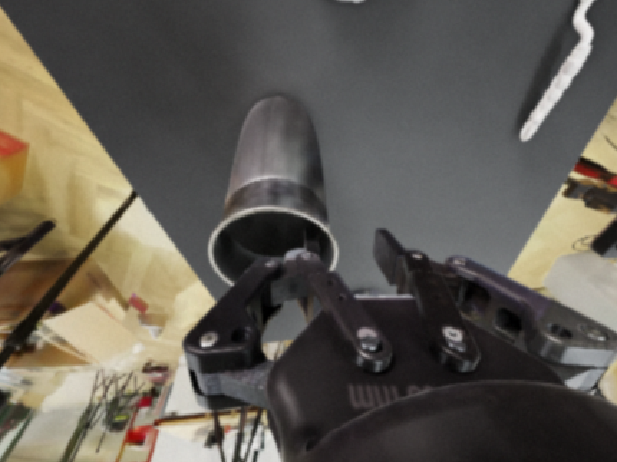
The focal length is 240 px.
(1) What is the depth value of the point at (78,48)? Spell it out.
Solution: Twenty-five centimetres
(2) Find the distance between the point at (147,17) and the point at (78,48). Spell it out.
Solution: Nine centimetres
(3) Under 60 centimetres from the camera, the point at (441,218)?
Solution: Yes
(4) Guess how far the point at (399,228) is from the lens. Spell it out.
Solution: Forty-six centimetres
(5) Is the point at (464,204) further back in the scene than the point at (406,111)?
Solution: Yes
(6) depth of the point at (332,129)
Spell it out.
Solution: Thirty-three centimetres
